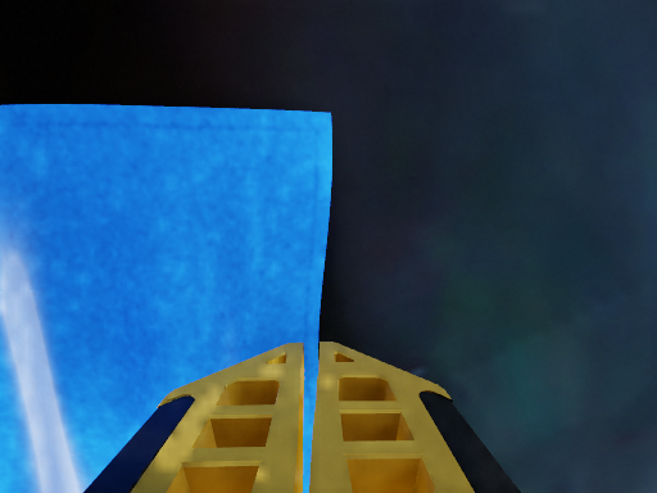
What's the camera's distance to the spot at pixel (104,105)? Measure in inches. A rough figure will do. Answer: 4 in
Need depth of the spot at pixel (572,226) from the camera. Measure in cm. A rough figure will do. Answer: 10 cm
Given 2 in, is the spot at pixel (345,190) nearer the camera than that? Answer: no
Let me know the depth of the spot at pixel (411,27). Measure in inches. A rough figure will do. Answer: 4 in
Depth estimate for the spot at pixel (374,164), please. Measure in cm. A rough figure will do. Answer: 10 cm
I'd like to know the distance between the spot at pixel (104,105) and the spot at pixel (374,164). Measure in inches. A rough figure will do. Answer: 3 in
